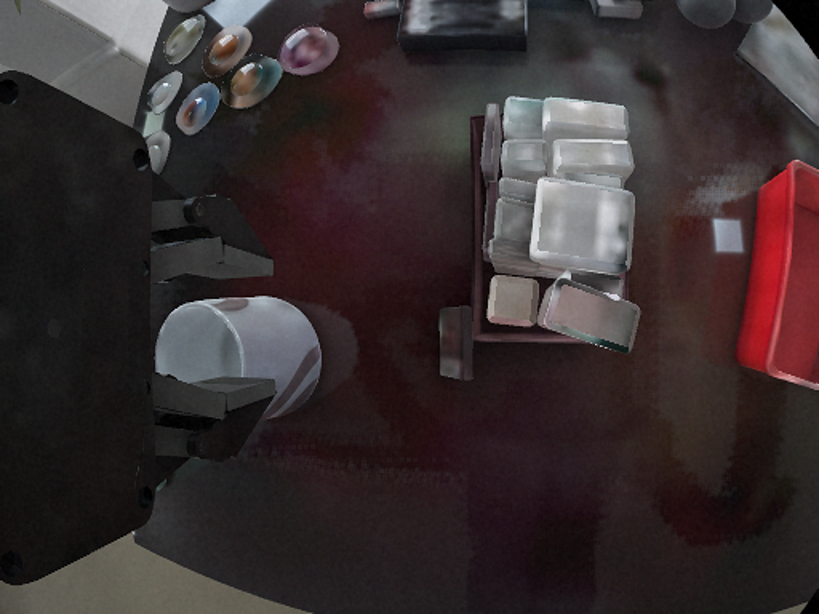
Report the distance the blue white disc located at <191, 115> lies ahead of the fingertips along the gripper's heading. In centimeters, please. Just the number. 16.3
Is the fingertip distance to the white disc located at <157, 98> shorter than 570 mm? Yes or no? yes
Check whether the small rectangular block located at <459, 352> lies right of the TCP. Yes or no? yes
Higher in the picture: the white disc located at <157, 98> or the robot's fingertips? the white disc located at <157, 98>
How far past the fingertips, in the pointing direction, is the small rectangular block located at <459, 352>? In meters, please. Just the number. 0.100
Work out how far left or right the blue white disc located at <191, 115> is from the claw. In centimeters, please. left: 18.4
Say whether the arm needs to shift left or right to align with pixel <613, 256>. right
